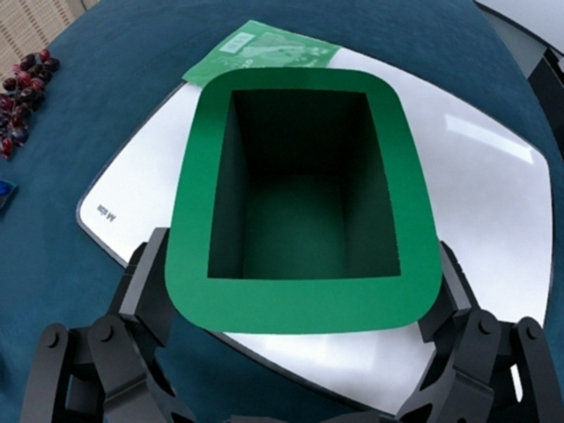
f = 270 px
Given the dark red grapes at (11,110) and the green tub at (267,234), return the one farther from the camera. Answer in a sentence. -> The dark red grapes are the more distant one.
please estimate depth for the spot at pixel (279,245)
Answer in millimeters. Answer in a sentence. -> That's 118 mm.
Nearer to camera: the spot at pixel (503,419), or the spot at pixel (505,304)? Tell me briefly. -> the spot at pixel (503,419)
What's the spatial distance between the dark red grapes at (11,110) and the spot at pixel (429,252)? Answer in millimeters. Answer in a sentence. -> The distance is about 342 mm.
Between the spot at pixel (227,62) and the spot at pixel (343,337), which is further from where the shot was taken? Tell me briefly. -> The spot at pixel (227,62), I'd say.
how far away is the spot at pixel (384,189) from the camera in this shot
Answer in millimeters. Tell me briefly. -> Looks like 70 mm.
How much distance separates the camera from the spot at pixel (429,252)? Answer in millimeters. Tell me briefly. -> Estimated at 60 mm.
